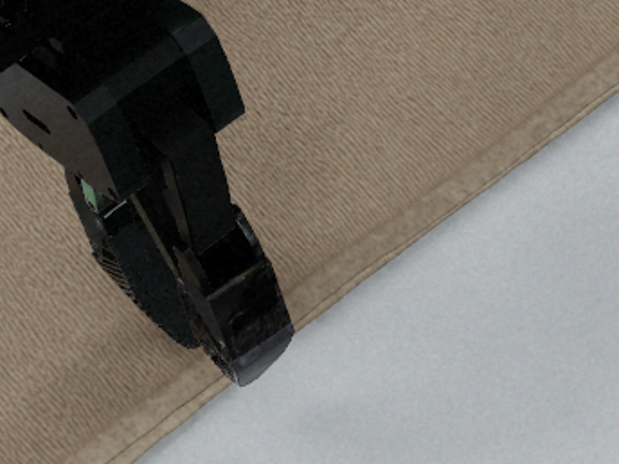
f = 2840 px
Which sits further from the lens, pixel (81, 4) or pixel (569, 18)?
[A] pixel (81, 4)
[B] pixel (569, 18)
B

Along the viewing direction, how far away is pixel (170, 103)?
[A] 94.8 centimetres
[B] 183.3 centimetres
A

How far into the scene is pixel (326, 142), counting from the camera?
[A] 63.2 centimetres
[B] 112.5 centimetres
B

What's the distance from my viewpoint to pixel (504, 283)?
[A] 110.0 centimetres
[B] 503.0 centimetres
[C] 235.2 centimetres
A

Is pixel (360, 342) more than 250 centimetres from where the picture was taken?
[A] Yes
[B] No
B

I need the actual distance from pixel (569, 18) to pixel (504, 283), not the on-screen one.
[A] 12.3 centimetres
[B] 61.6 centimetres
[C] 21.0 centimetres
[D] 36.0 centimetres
A

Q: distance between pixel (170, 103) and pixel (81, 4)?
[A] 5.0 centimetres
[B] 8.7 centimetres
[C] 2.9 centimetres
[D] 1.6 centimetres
A

